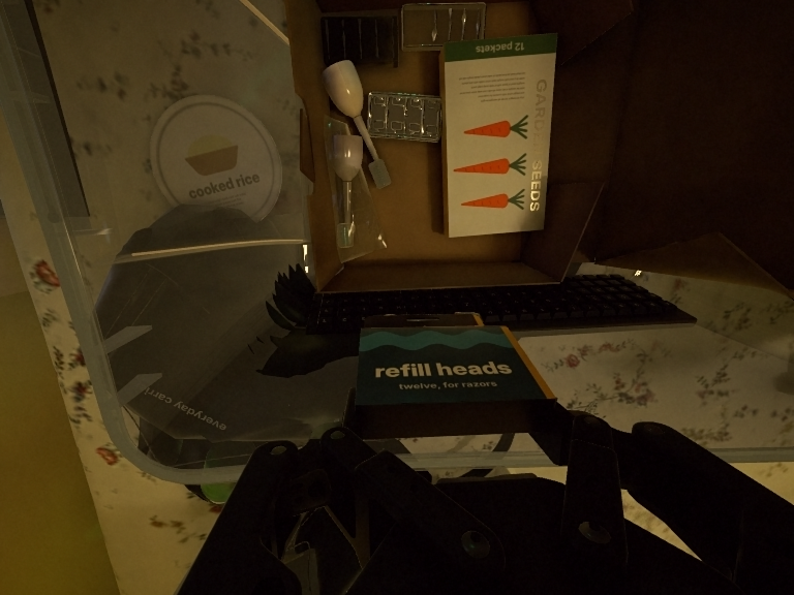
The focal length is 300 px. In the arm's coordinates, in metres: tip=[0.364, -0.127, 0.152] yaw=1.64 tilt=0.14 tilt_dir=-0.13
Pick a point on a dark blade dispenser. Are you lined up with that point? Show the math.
Dark blade dispenser: at (383, 52)
Spot straight below the gripper: (407, 292)
Offset right in the image ≈ -0.027 m
Offset up in the image ≈ 0.248 m
Image right, in the arm's axes = (cos(yaw), sin(yaw)) = (cos(1.64), sin(1.64)) = (-0.069, 0.998)
Image up, in the arm's axes = (-sin(yaw), cos(yaw)) = (-0.998, -0.069)
Move = offset right × image right + offset up × image up = -0.027 × (-0.069, 0.998) + 0.248 × (-0.998, -0.069) = (-0.246, -0.044) m
New position = tip + move = (0.364, -0.127) + (-0.246, -0.044) = (0.118, -0.171) m
Length of the move = √((-0.246)² + (-0.044)²) = 0.250 m
Lined up (within 0.02 m)? 0.250 ≥ 0.02, so no
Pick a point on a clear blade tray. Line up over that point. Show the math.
Clear blade tray: at (393, 107)
Spot straight below the gripper: (407, 292)
Offset right in the image ≈ -0.015 m
Offset up in the image ≈ 0.198 m
Image right, in the arm's axes = (cos(yaw), sin(yaw)) = (cos(1.64), sin(1.64)) = (-0.069, 0.998)
Image up, in the arm's axes = (-sin(yaw), cos(yaw)) = (-0.998, -0.069)
Move = offset right × image right + offset up × image up = -0.015 × (-0.069, 0.998) + 0.198 × (-0.998, -0.069) = (-0.197, -0.029) m
New position = tip + move = (0.364, -0.127) + (-0.197, -0.029) = (0.167, -0.156) m
Length of the move = √((-0.197)² + (-0.029)²) = 0.199 m
Lined up before the move (within 0.02 m)? 0.199 ≥ 0.02, so no
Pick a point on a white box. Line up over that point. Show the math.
White box: at (499, 114)
Spot straight below the gripper: (407, 292)
Offset right in the image ≈ 0.093 m
Offset up in the image ≈ 0.188 m
Image right, in the arm's axes = (cos(yaw), sin(yaw)) = (cos(1.64), sin(1.64)) = (-0.069, 0.998)
Image up, in the arm's axes = (-sin(yaw), cos(yaw)) = (-0.998, -0.069)
Move = offset right × image right + offset up × image up = 0.093 × (-0.069, 0.998) + 0.188 × (-0.998, -0.069) = (-0.194, 0.080) m
New position = tip + move = (0.364, -0.127) + (-0.194, 0.080) = (0.170, -0.047) m
Length of the move = √((-0.194)² + 0.080²) = 0.210 m
Lined up before the move (within 0.02 m)? 0.210 ≥ 0.02, so no
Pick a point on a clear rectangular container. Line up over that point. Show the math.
Clear rectangular container: at (417, 24)
Spot straight below the gripper: (407, 292)
Offset right in the image ≈ 0.009 m
Offset up in the image ≈ 0.275 m
Image right, in the arm's axes = (cos(yaw), sin(yaw)) = (cos(1.64), sin(1.64)) = (-0.069, 0.998)
Image up, in the arm's axes = (-sin(yaw), cos(yaw)) = (-0.998, -0.069)
Move = offset right × image right + offset up × image up = 0.009 × (-0.069, 0.998) + 0.275 × (-0.998, -0.069) = (-0.275, -0.010) m
New position = tip + move = (0.364, -0.127) + (-0.275, -0.010) = (0.089, -0.137) m
Length of the move = √((-0.275)² + (-0.010)²) = 0.275 m
Lined up before the move (within 0.02 m)? 0.275 ≥ 0.02, so no
